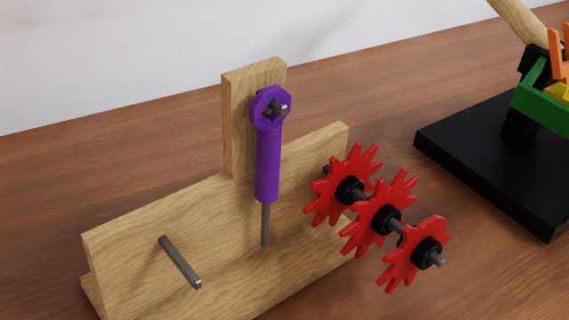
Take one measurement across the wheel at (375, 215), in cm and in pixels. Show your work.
Actual size ≈ 8.3 cm
Edge pixels: (340, 252), (415, 175)
Size in the image = √((415 - 340)² + (252 - 175)²) = 107 px
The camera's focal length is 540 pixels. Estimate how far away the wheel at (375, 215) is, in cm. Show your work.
Depth = focal length · actual size / size in the image = 540 · 8.3 / 107 = 41.9 cm
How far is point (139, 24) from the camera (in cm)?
58.3
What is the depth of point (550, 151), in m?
0.566
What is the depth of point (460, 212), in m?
0.525
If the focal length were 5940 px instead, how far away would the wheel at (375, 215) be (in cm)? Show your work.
Depth = focal length · actual size / size in the image = 5940 · 8.3 / 107 = 460.8 cm
